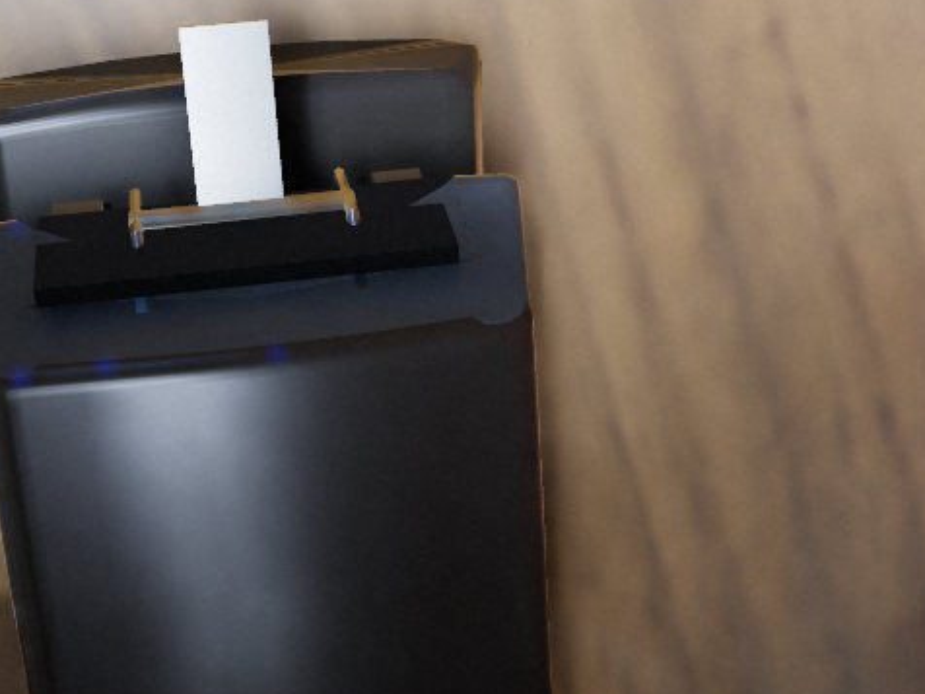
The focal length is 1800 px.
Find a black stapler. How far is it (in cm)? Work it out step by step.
Location: (309, 354)
Edges: (5, 563), (543, 531)
Size in pixels = sqrt((543 - 5)**2 + (563 - 531)**2) = 539 px
Physical size ~ 3.1 cm
Depth = focal length * physical size / size in pixels = 1800 * 3.1 / 539 = 10.4 cm
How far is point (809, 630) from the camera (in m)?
0.163
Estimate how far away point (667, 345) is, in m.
0.148
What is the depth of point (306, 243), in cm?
10.6
